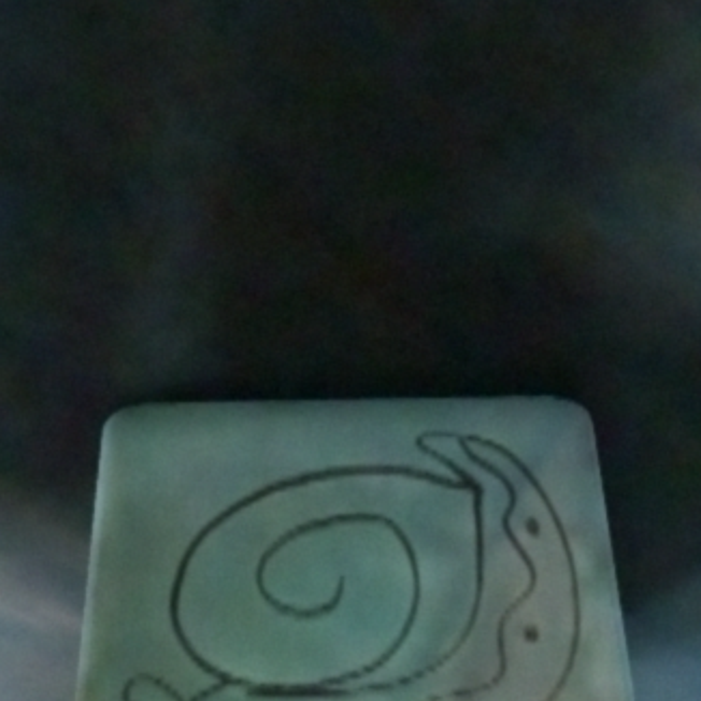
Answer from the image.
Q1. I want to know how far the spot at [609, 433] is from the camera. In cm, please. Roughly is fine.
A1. 11

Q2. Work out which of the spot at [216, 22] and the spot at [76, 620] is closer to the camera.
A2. spot at [216, 22]

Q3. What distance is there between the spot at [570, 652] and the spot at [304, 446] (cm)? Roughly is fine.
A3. 2

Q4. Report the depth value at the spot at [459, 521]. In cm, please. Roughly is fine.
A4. 10

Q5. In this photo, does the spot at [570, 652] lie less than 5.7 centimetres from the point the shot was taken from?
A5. no

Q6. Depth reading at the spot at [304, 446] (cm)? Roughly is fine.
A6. 10

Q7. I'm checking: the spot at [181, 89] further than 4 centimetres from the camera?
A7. yes

